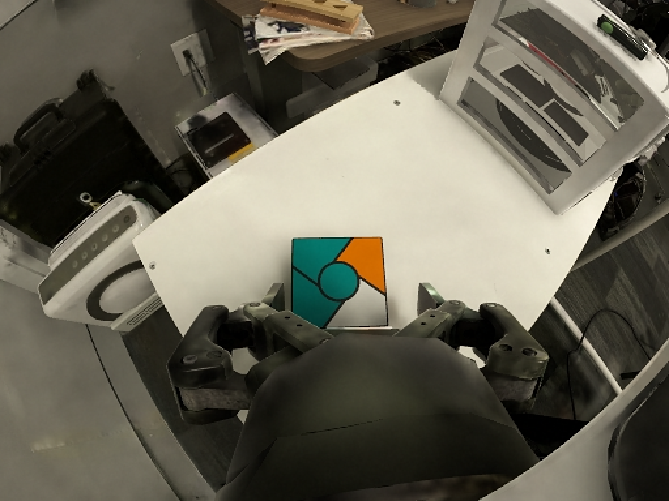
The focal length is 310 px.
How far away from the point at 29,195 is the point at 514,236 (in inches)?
42.03

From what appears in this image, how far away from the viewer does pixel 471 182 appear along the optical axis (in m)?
0.28

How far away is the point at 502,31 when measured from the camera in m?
0.20

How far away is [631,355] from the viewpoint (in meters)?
0.96

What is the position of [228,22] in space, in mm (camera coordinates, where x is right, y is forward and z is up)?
(-364, 833, 779)

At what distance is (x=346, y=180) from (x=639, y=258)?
73.07 inches

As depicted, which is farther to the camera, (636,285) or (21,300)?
(636,285)

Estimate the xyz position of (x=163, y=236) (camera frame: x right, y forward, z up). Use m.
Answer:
(-0.154, 0.256, 0.012)

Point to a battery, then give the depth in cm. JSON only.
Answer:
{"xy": [618, 37], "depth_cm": 13.6}

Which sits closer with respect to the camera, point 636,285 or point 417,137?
point 417,137

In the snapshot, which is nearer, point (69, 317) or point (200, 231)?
point (200, 231)

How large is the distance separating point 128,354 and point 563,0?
4.481 ft

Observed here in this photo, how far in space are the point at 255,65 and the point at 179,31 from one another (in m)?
0.33

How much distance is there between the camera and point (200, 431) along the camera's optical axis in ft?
2.83

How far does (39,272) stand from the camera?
2.287ft

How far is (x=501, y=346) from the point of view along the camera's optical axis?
0.346ft

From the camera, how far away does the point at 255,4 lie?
20.81 inches

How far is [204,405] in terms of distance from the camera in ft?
0.32
